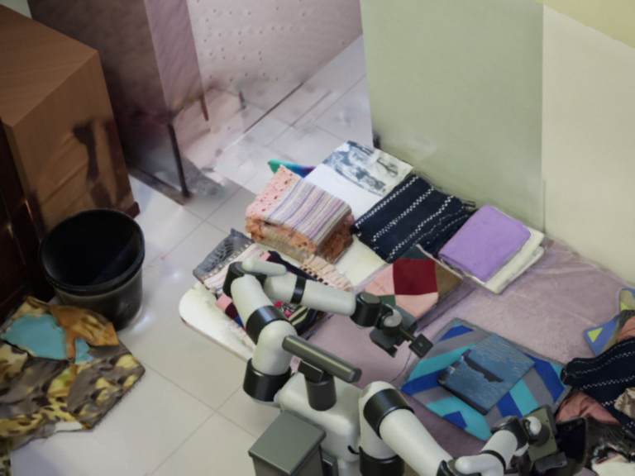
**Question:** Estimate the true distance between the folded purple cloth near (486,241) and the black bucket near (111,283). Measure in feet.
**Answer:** 4.1 ft

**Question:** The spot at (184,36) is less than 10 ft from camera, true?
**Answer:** Nope

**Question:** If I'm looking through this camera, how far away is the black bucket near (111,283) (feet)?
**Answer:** 17.1 ft

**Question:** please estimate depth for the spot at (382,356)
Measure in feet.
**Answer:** 14.3 ft

